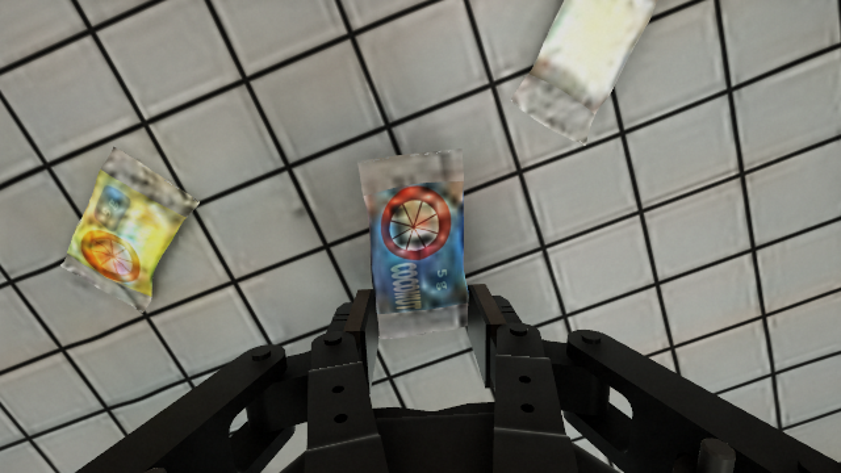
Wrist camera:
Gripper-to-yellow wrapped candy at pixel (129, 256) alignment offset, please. 5.0 inches left, 0.6 inches up.
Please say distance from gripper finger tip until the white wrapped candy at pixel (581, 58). 4.7 inches.
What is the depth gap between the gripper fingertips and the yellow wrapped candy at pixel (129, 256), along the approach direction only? 1.2 inches.
